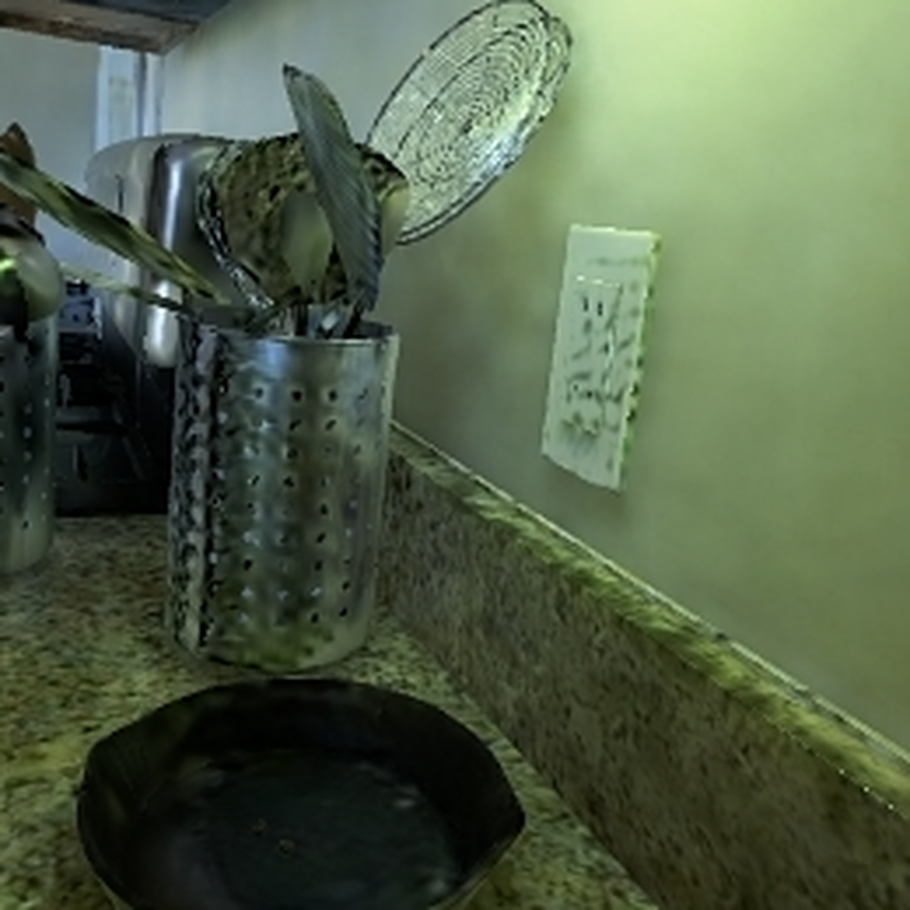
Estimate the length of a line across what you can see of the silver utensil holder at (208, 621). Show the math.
Real size ~ 17.5 cm
Opposite edges: (273, 668), (286, 336)
Size in the image = sqrt((286 - 273)**2 + (668 - 336)**2) = 332 px
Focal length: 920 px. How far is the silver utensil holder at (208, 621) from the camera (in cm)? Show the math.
Distance = focal length * real size / size in the image = 920 * 17.5 / 332 = 48.5 cm
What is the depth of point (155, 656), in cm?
49.0
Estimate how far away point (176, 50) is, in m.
1.567
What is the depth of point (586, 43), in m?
0.441
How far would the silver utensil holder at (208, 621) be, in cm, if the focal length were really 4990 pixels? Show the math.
Distance = focal length * real size / size in the image = 4990 * 17.5 / 332 = 263.0 cm
